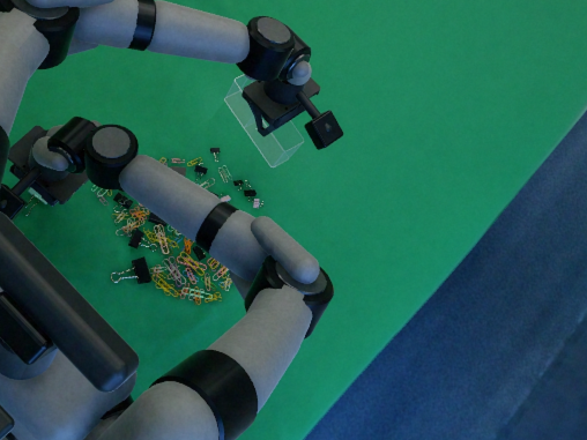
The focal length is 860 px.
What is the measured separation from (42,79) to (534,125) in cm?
92.8

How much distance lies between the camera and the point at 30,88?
4.352ft

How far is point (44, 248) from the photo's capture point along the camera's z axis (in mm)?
1243

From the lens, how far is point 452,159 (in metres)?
1.573

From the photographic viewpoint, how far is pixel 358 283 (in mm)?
1407

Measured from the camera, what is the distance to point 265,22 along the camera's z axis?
1062 mm

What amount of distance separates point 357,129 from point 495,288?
1084mm

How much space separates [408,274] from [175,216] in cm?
55.2

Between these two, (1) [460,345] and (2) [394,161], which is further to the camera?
(1) [460,345]

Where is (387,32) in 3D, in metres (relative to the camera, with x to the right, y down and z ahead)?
(0.179, -0.356, 1.630)

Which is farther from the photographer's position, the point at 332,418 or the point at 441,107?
the point at 332,418

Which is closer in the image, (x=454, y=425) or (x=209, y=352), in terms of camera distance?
(x=209, y=352)

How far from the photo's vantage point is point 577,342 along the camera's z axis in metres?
2.469

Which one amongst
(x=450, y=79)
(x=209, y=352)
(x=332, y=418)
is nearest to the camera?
(x=209, y=352)

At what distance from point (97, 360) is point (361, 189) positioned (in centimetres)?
85.6

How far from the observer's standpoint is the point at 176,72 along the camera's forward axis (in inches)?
56.32

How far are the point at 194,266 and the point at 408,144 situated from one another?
47.9 cm

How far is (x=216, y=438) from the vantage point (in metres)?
0.750

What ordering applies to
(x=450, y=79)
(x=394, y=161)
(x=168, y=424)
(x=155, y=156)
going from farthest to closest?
(x=450, y=79) → (x=394, y=161) → (x=155, y=156) → (x=168, y=424)

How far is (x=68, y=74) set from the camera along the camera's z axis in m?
1.358

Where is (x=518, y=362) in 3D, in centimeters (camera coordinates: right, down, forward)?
(62.3, 39.4, 237.2)

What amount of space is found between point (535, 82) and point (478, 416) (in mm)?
963

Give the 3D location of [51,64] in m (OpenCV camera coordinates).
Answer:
(-0.265, -0.171, 0.945)
